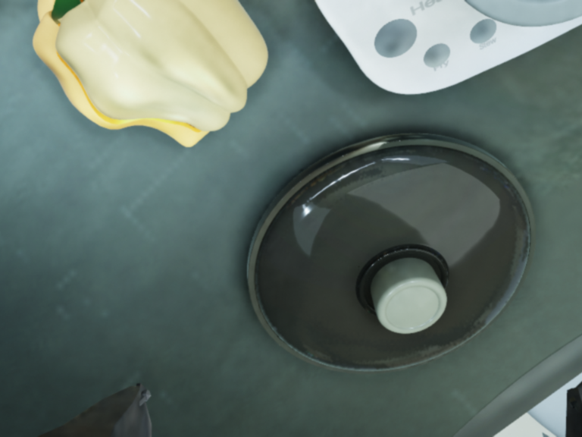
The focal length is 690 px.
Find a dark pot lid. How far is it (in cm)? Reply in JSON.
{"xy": [387, 298], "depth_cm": 24.4}
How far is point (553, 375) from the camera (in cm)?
33.4
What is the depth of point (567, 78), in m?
0.242
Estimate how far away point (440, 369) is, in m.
0.316
